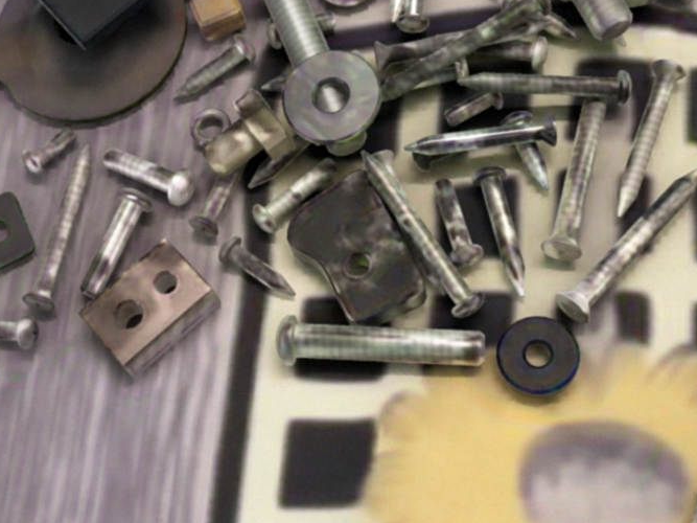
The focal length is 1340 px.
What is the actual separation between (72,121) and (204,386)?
5.3cm

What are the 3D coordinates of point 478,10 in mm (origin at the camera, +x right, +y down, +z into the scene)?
(22, -42, 226)

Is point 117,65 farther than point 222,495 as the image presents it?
Yes

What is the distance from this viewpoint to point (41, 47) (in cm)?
22.7

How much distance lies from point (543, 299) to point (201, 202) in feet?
0.188

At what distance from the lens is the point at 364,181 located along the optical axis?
8.28 inches

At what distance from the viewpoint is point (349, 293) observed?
0.204m

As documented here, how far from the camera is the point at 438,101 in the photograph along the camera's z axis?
22.1cm

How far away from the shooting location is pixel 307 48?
0.704 feet

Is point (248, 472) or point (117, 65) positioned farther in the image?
point (117, 65)

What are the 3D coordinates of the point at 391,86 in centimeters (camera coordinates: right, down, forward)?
(0.7, -2.8, 21.4)

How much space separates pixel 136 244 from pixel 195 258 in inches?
0.42

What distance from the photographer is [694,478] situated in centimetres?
19.5

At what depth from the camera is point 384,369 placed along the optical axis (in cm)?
20.5

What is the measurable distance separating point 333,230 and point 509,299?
0.029m

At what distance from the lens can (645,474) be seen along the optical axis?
0.196m
